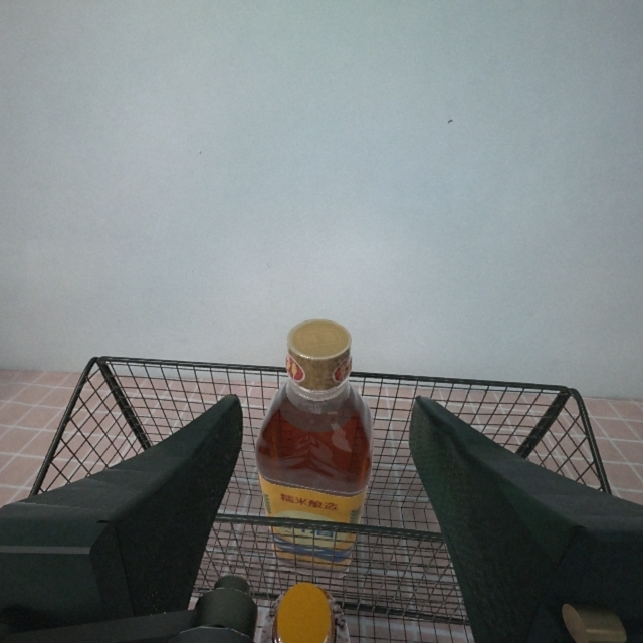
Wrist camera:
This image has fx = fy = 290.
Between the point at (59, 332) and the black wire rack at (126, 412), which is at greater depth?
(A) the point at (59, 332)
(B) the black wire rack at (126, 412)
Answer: A
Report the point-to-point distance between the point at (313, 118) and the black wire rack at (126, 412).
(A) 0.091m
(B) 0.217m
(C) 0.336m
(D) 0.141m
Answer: C
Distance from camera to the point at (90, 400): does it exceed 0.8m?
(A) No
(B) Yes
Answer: A
